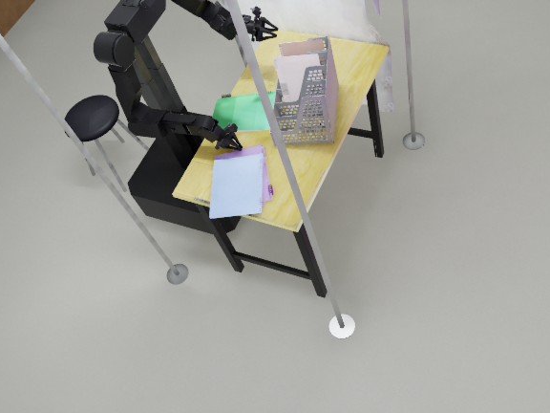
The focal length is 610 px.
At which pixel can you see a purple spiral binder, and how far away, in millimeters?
[231,154], 2553 millimeters

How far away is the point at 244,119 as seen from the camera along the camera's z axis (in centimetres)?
264.0

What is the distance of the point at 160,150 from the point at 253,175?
1059mm

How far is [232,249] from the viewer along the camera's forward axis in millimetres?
2943

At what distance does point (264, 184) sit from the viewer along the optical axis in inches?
95.42

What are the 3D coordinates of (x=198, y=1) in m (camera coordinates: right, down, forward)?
(-0.334, -0.890, 2.635)

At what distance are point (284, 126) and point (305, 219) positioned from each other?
25.72 inches

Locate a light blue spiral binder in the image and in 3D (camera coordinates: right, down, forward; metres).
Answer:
(233,183), at (-0.168, -0.095, 2.457)

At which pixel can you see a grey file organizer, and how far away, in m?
[331,94], 2.427 m

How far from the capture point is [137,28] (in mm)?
2363

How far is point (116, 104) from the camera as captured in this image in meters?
3.35

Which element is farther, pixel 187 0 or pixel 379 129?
pixel 379 129

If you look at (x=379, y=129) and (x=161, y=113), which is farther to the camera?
(x=379, y=129)

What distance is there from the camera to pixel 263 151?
8.276 feet

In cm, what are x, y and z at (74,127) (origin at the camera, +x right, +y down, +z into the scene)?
(-109.2, -43.0, 330.3)

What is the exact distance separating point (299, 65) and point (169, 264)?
4.045 feet

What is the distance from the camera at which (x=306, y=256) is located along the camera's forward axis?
8.524 feet

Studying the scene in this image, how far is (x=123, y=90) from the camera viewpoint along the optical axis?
2.44 meters

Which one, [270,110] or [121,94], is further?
[121,94]

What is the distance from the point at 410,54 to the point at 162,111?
1.16 metres
